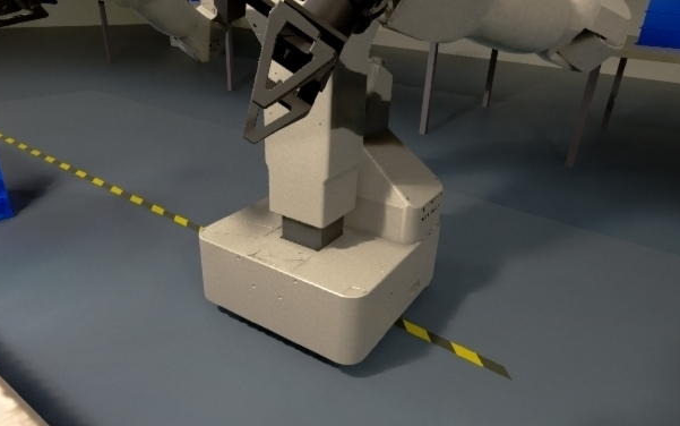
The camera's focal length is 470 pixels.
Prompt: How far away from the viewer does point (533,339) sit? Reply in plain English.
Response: Its depth is about 125.9 cm.

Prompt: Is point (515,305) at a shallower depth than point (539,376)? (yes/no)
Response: no

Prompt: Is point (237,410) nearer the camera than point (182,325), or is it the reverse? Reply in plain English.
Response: Point (237,410), it seems.

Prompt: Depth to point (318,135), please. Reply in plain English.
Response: That's 101.6 cm.

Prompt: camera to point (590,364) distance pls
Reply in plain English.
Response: 118.1 cm or so.

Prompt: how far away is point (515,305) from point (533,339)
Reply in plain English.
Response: I get 15.1 cm.

